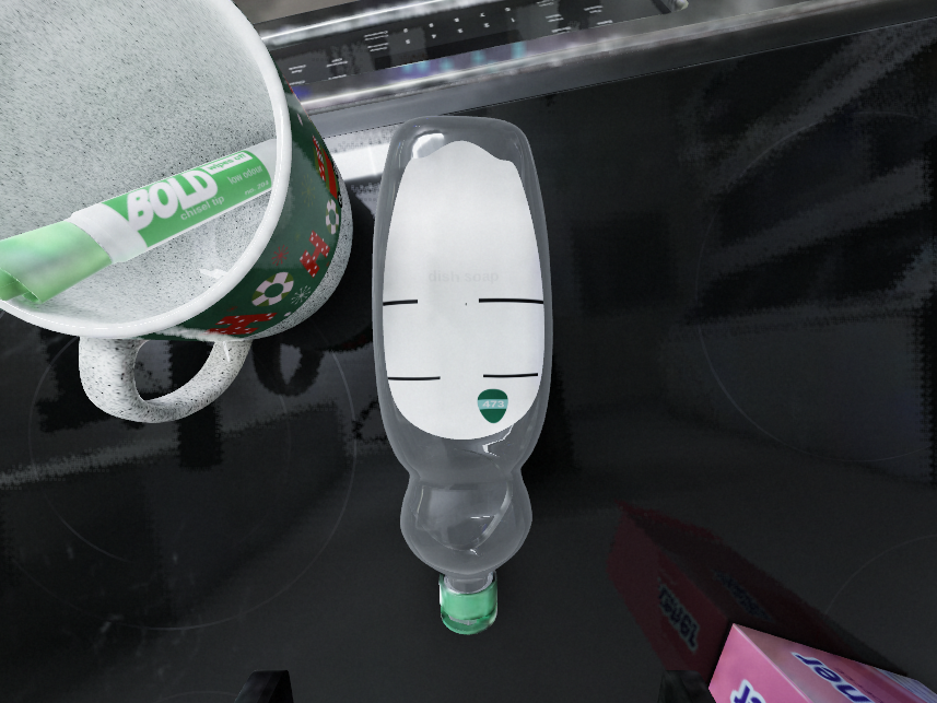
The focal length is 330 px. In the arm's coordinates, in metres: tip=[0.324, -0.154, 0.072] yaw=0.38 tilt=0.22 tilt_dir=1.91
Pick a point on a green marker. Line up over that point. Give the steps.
Green marker: pixel (205, 185)
Where the gripper would land: (474, 535)
Gap right in the image ≈ -0.111 m
Gap up in the image ≈ 0.149 m
Image right, in the arm's axes = (cos(yaw), sin(yaw)) = (cos(0.38), sin(0.38)) = (0.929, 0.371)
Image up, in the arm's axes = (-sin(yaw), cos(yaw)) = (-0.371, 0.929)
Move = gap right × image right + gap up × image up = -0.111 × (0.929, 0.371) + 0.149 × (-0.371, 0.929) = (-0.158, 0.097) m
Goal = tip + move = (0.324, -0.154) + (-0.158, 0.097) = (0.166, -0.057) m
Length of the move = √((-0.158)² + 0.097²) = 0.185 m
Lined up already (within 0.02 m)? 0.185 ≥ 0.02, so no
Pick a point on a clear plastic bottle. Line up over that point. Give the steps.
Clear plastic bottle: pixel (433, 299)
Where the gripper would land: (474, 535)
Gap right in the image ≈ -0.018 m
Gap up in the image ≈ 0.103 m
Image right, in the arm's axes = (cos(yaw), sin(yaw)) = (cos(0.38), sin(0.38)) = (0.929, 0.371)
Image up, in the arm's axes = (-sin(yaw), cos(yaw)) = (-0.371, 0.929)
Move = gap right × image right + gap up × image up = -0.018 × (0.929, 0.371) + 0.103 × (-0.371, 0.929) = (-0.055, 0.089) m
Goal = tip + move = (0.324, -0.154) + (-0.055, 0.089) = (0.269, -0.065) m
Length of the move = √((-0.055)² + 0.089²) = 0.105 m
Lined up already (within 0.02 m)? 0.105 ≥ 0.02, so no
